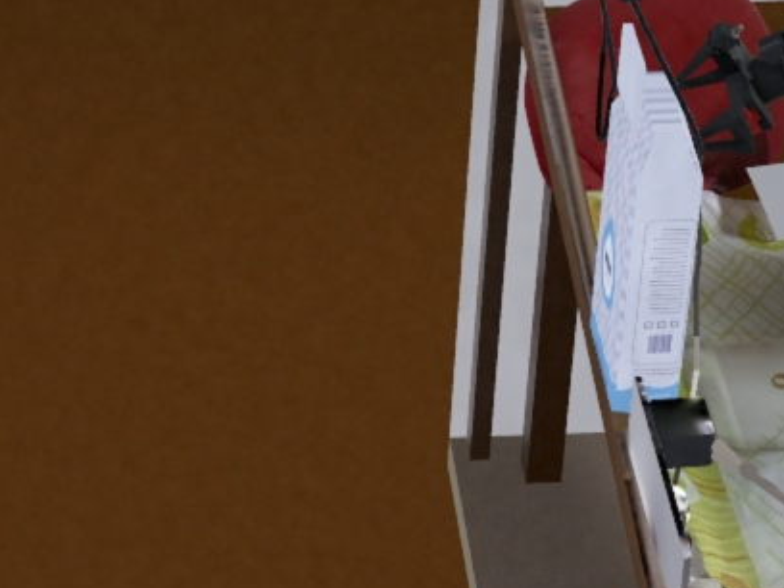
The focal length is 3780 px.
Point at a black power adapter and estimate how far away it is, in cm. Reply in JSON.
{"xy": [694, 425], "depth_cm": 372.0}
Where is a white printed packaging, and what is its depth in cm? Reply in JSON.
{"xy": [644, 114], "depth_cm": 387.1}
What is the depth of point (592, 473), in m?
5.29
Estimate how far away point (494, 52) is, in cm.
491.4
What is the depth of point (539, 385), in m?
5.15
